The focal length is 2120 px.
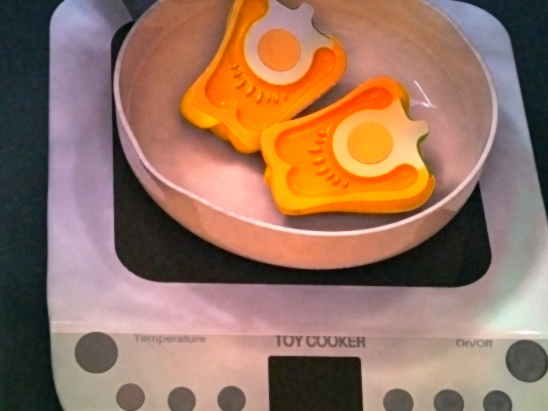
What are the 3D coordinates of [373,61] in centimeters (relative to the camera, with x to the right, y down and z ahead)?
(3.2, -4.7, 69.0)

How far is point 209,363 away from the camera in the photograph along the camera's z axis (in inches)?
24.10

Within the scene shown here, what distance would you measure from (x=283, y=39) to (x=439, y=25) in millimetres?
51

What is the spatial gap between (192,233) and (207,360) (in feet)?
0.151

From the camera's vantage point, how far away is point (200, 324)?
617 millimetres

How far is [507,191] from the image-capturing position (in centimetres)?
66.7

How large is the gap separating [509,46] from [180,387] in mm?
182

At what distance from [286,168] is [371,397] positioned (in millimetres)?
76

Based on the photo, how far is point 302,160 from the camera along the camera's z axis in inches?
25.30

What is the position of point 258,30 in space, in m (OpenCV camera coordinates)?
(-0.005, -0.055, 0.662)

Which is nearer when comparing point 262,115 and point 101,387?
point 101,387

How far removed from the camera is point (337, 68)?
66.6cm

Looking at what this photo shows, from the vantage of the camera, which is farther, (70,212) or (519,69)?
(519,69)

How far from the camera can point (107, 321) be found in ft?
2.015

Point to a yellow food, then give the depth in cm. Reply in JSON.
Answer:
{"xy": [285, 75], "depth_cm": 66.1}

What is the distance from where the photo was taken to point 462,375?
2.036ft

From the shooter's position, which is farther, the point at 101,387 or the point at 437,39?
the point at 437,39

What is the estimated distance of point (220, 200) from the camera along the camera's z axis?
64.6 centimetres
